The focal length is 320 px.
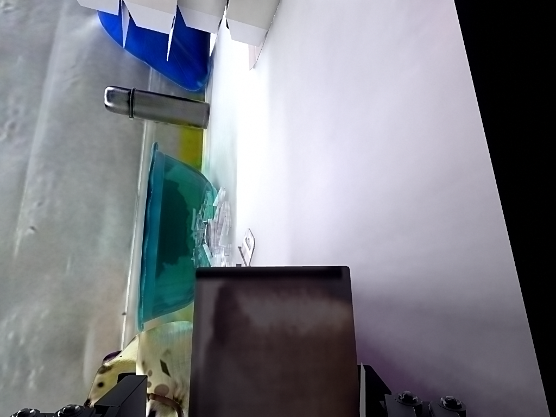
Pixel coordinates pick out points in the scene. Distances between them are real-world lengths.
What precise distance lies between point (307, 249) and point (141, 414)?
0.140 m

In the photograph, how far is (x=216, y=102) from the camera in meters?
0.702

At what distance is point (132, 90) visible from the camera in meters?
0.732

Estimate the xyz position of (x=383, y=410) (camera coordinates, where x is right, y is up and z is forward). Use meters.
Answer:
(0.028, -0.053, 0.084)

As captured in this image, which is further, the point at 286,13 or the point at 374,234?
the point at 286,13

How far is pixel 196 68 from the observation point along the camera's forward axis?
32.91 inches

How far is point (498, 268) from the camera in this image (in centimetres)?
9.8

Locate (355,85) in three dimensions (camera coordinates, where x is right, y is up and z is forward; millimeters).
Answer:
(45, 70, 181)

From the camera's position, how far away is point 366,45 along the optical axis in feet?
0.572

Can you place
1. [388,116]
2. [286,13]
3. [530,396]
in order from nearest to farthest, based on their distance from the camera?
[530,396]
[388,116]
[286,13]

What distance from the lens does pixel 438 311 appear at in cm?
11.7

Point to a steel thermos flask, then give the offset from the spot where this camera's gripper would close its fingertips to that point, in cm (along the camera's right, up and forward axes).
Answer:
(174, 113), offset (-24.1, 29.4, 65.9)

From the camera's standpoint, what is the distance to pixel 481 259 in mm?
103

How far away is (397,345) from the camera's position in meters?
0.135

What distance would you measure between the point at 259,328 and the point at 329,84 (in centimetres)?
17.0

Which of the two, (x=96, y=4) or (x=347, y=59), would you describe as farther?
(x=96, y=4)

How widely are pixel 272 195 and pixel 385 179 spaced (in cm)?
16.1

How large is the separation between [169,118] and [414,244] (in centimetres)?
75.5
